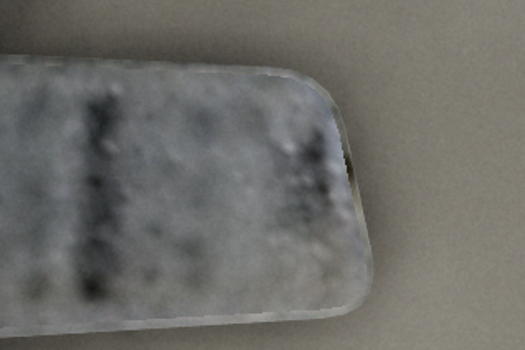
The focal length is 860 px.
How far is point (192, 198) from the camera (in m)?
0.158
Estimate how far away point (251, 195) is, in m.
0.161
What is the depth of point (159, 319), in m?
0.154
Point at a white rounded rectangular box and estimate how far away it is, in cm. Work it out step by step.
Pixel: (127, 210)
Endpoints: (118, 59), (118, 330)
Apparent size = 330 - 59 = 271 px
Real size ~ 4.8 cm
Depth = focal length * real size / apparent size = 860 * 4.8 / 271 = 15.2 cm
